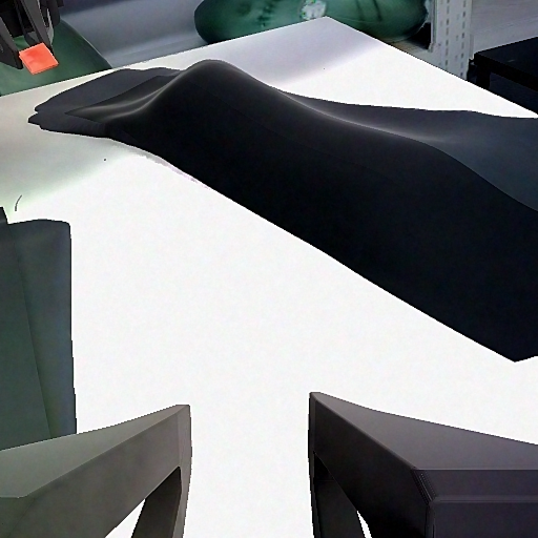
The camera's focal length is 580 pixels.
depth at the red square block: 0.343 m.
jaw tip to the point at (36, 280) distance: 0.293 m.
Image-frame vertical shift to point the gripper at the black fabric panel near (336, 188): Up.
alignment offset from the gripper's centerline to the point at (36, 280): 0.146 m left, 0.036 m down.
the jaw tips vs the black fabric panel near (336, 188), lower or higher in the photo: Lower.
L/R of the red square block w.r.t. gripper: Left.
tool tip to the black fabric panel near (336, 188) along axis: 0.267 m.
